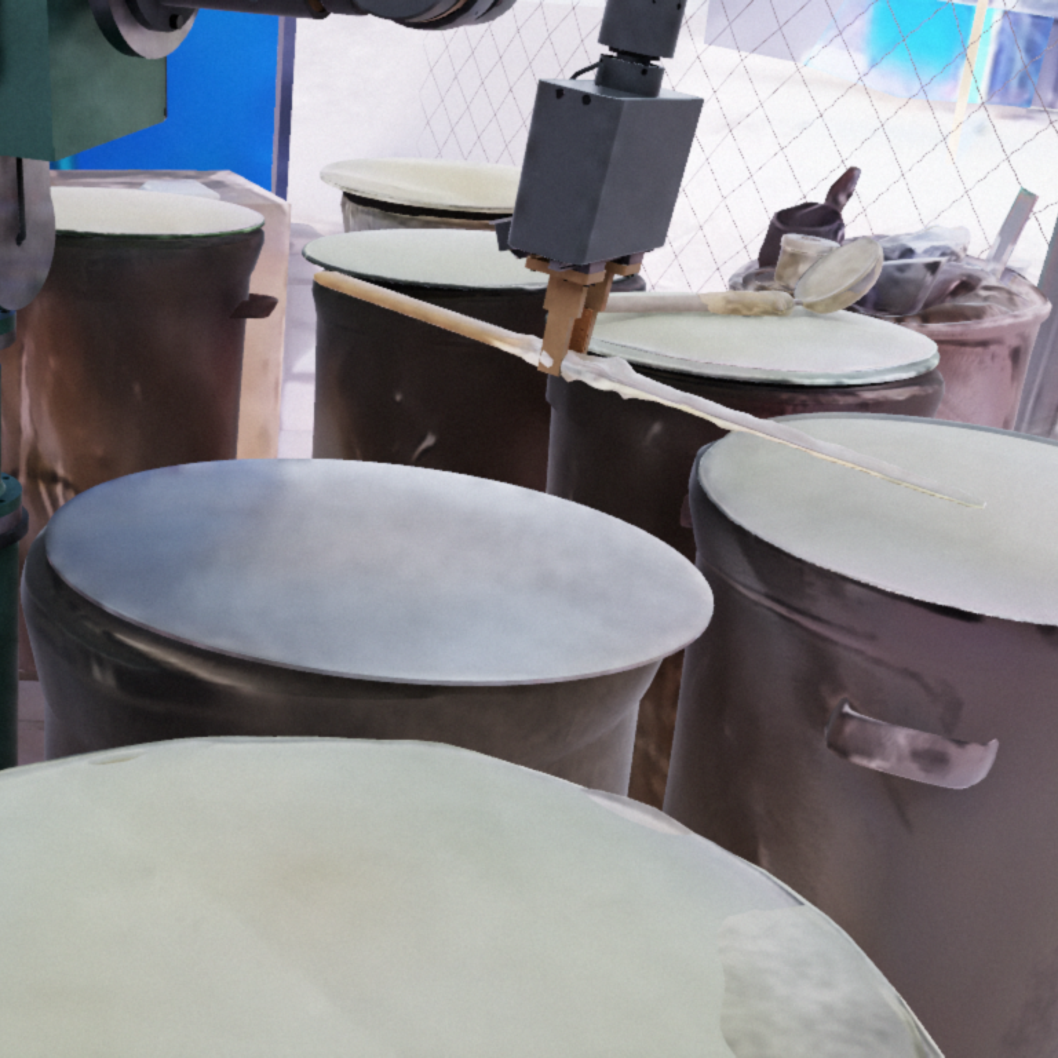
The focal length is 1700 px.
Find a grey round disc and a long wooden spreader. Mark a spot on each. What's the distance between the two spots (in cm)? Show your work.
Grey round disc: at (518, 587), depth ≈ 95.6 cm
Long wooden spreader: at (576, 367), depth ≈ 95.4 cm
Difference in the image plane ≈ 12.8 cm
Depth difference = 95.6 - 95.4 = 0.2 cm
Total distance = sqrt(difference in the image plane^2 + depth difference^2) = sqrt(12.8^2 + 0.2^2) = 12.8 cm
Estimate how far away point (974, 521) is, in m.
1.151
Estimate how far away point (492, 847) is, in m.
0.683
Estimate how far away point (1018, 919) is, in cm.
117.8
